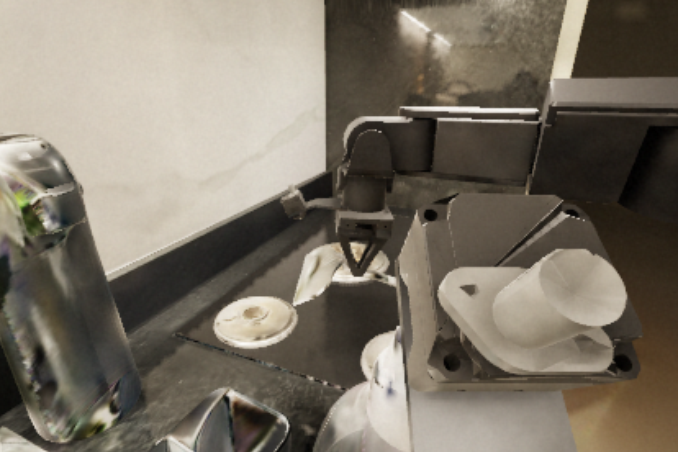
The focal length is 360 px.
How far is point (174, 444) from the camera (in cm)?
27.3
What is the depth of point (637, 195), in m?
0.35
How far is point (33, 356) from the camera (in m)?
0.35
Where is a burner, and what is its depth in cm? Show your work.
Pixel: (238, 325)
Endpoints: (214, 322), (296, 322)
Span in the image = 296 - 214 = 82 px
Real span ≈ 12.9 cm
Distance from the camera = focal length · real span / span in the image = 360 · 12.9 / 82 = 56.6 cm
